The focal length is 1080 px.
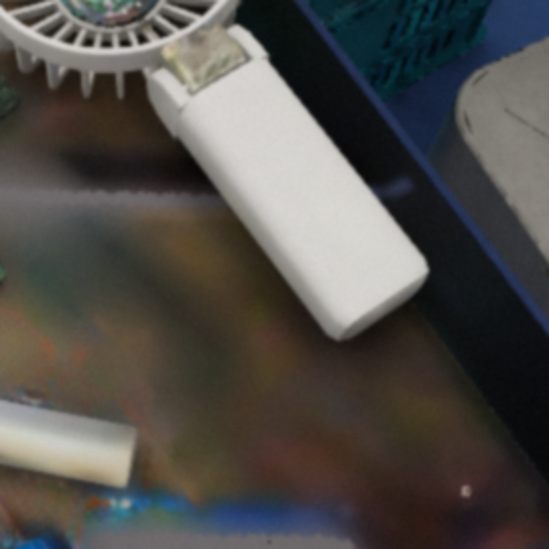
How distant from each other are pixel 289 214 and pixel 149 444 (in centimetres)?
5.4

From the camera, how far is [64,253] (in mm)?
228

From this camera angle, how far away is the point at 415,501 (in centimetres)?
21.6

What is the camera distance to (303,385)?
223mm

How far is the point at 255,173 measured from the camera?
0.715 feet

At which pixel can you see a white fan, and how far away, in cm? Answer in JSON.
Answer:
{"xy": [112, 1], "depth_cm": 24.5}

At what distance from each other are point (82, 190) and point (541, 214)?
0.641 m

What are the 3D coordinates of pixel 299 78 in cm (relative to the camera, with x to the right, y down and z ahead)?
(0.5, -4.5, 25.2)

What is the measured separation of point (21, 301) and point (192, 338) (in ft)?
0.121

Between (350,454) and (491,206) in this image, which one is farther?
(491,206)

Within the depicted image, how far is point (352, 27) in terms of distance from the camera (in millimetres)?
963

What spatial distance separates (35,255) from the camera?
22.7cm

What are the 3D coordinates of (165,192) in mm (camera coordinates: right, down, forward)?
(-24, -18, 236)

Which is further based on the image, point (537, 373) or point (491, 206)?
point (491, 206)

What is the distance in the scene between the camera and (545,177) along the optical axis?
0.842 meters

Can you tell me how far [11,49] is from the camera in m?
0.243

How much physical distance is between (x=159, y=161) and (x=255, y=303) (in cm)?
3.9
